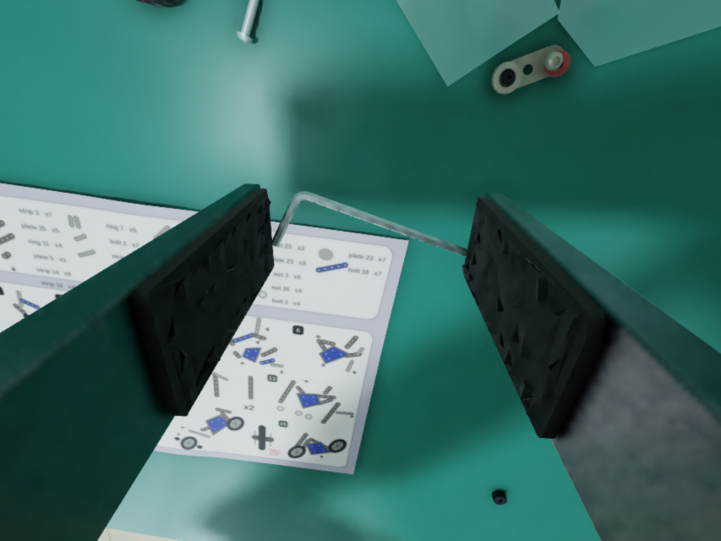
**Question:** Does the silver hex key at (305,197) or the surface at (379,91) sit farther from the camera? Answer in a sentence.
**Answer:** It would be the surface at (379,91).

**Question:** What depth does the camera see the surface at (177,97) at? Round it. Tell me briefly.
**Answer:** 0.13 meters or so.

**Question:** i need the depth for the surface at (244,178)
Round it. Answer in a sentence.
**Answer:** Its depth is about 0.14 meters.

**Question:** Not the pixel distance, the real one: how far is the silver hex key at (305,197) from the surface at (244,178)? Round it. Answer in a sentence.
**Answer:** I'd say 0.07 meters.

**Question:** Which is closest to the camera between the surface at (331,207) and the surface at (709,352)? Tell me briefly.
**Answer:** Going with the surface at (709,352).

**Question:** dist the surface at (400,538) to the surface at (188,500)? Round it. Answer in a sentence.
**Answer:** I'd say 0.16 meters.

**Question:** How far is the surface at (188,500) from me, looking through this camera? Round it. Tell me briefly.
**Answer:** Approximately 0.26 meters.

**Question:** In the actual world, the surface at (379,91) is how far from the surface at (331,207)? Round it. Answer in a sentence.
**Answer:** The distance is about 0.07 meters.

